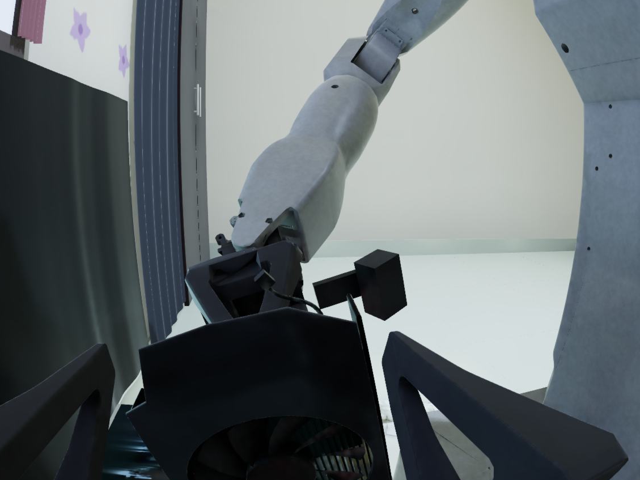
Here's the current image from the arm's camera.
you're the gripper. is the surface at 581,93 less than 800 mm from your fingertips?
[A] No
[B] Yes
B
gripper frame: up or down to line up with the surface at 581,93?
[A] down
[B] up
B
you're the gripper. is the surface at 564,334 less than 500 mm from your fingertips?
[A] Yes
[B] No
A
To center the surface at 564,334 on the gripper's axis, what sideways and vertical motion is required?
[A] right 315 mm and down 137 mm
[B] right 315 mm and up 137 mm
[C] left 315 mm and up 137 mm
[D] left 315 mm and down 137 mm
A
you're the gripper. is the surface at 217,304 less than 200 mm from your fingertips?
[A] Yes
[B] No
A
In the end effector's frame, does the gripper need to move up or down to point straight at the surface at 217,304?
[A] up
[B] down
B
